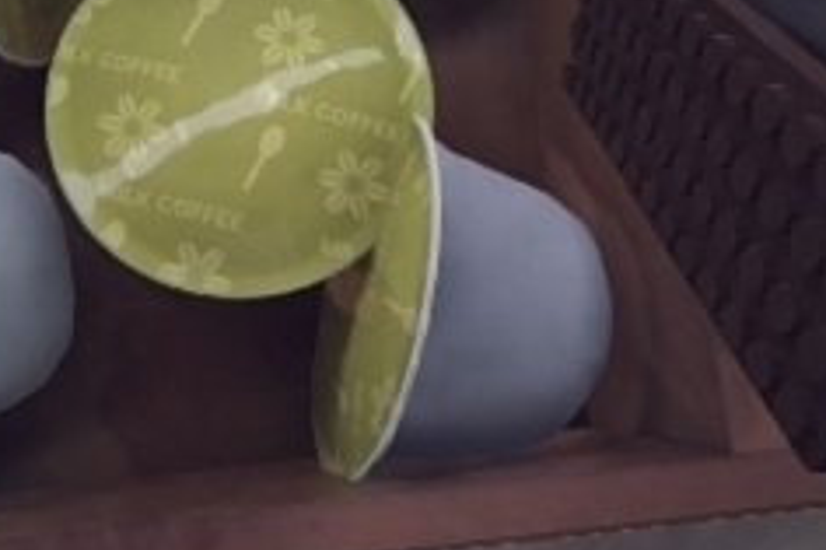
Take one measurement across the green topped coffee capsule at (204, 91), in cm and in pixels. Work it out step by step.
Physical size ≈ 5.1 cm
Opposite edges: (70, 20), (388, 190)
Size in pixels = √((388 − 70)² + (190 − 20)²) = 361 px
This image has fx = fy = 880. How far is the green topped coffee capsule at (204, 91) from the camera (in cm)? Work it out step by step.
Depth = focal length × physical size / size in pixels = 880 × 5.1 / 361 = 12.4 cm
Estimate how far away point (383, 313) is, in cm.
11.2
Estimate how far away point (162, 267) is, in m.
0.12
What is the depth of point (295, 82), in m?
0.12
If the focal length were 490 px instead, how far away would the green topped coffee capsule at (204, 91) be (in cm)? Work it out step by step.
Depth = focal length × physical size / size in pixels = 490 × 5.1 / 361 = 6.9 cm
